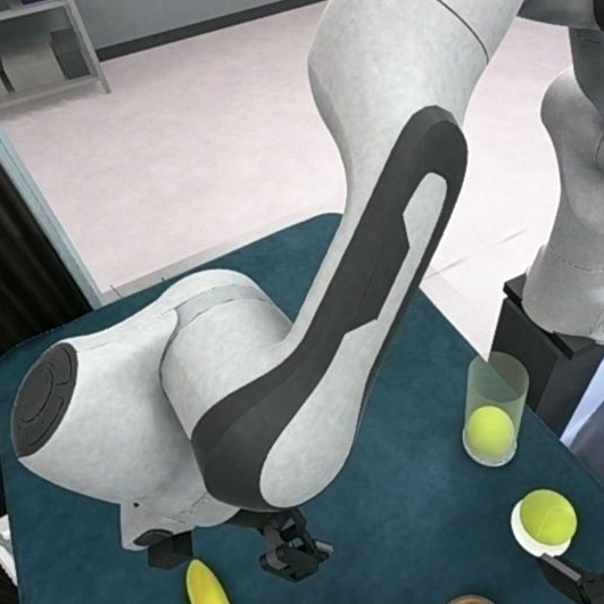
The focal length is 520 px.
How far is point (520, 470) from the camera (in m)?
0.71
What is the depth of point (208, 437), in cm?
27.8
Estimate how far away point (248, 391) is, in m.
0.28
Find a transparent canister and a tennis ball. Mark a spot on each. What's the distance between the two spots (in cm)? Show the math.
Transparent canister: pixel (498, 423), depth ≈ 63.9 cm
Tennis ball: pixel (556, 524), depth ≈ 60.5 cm
Difference in the image plane ≈ 12.2 cm
Depth difference = 63.9 - 60.5 = 3.4 cm
Total distance = sqrt(difference in the image plane^2 + depth difference^2) = sqrt(12.2^2 + 3.4^2) = 12.7 cm
